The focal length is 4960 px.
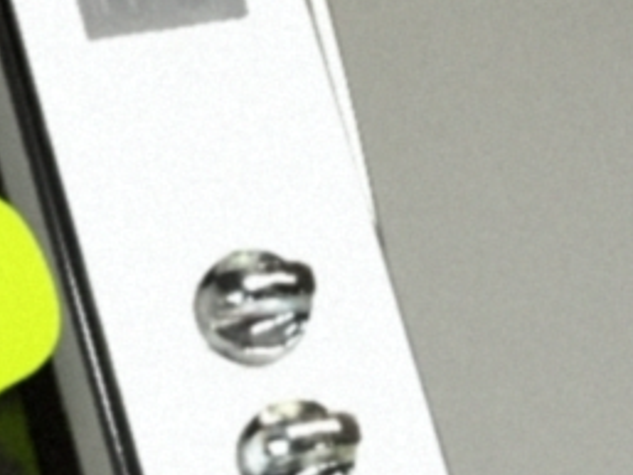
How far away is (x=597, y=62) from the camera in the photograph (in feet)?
10.454

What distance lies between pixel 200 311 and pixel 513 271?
40.21 inches

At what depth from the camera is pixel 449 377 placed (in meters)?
3.118

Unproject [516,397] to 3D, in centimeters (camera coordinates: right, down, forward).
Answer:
(12.5, 10.0, 311.3)

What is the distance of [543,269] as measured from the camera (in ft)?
10.304

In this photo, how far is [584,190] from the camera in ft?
10.360

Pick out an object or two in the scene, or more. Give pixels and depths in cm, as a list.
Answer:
- green bowl (18, 281): 203.5 cm
- stove knob (311, 466): 211.1 cm

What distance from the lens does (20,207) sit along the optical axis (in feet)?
6.991

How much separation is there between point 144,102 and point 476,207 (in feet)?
3.246

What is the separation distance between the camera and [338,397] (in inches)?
84.62

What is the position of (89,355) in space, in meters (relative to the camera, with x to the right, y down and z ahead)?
(-0.097, 0.051, 2.131)

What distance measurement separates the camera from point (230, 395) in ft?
7.012

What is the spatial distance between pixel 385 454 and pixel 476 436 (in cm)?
96.3

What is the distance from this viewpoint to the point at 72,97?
217.5 cm
